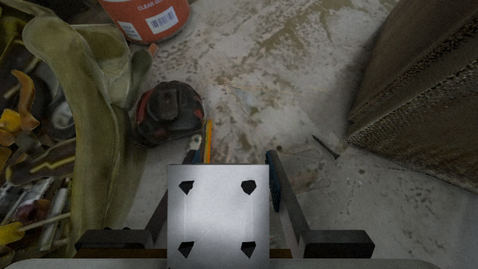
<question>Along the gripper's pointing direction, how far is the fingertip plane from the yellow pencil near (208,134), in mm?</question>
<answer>Roughly 61 millimetres</answer>
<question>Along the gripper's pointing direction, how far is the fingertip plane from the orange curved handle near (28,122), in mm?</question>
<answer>Roughly 27 millimetres</answer>
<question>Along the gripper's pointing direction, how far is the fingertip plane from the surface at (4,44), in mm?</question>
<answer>Roughly 109 millimetres</answer>
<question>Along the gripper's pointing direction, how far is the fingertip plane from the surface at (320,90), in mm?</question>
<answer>Roughly 104 millimetres</answer>
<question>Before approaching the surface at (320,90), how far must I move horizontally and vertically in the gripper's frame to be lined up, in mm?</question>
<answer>Right by 110 millimetres, then up by 41 millimetres</answer>
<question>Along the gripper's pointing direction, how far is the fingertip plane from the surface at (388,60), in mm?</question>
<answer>Roughly 56 millimetres</answer>
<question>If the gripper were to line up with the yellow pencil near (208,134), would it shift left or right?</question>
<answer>Left</answer>
